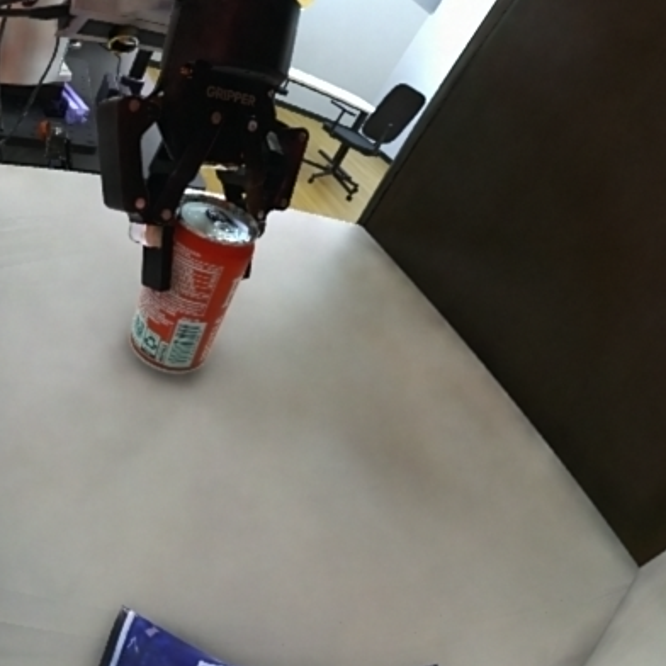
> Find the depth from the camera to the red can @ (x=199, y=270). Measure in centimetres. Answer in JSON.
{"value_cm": 24.3}
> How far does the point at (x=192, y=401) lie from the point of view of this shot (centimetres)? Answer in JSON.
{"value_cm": 28.2}
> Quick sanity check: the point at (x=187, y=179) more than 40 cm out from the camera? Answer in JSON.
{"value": false}
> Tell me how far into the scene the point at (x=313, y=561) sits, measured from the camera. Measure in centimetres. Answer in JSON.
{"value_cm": 23.4}
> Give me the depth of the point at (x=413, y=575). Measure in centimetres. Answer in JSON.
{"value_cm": 25.5}
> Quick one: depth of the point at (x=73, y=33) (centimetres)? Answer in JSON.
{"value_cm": 22.2}
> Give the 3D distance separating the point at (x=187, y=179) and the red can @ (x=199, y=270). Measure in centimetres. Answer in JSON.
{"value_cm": 5.0}
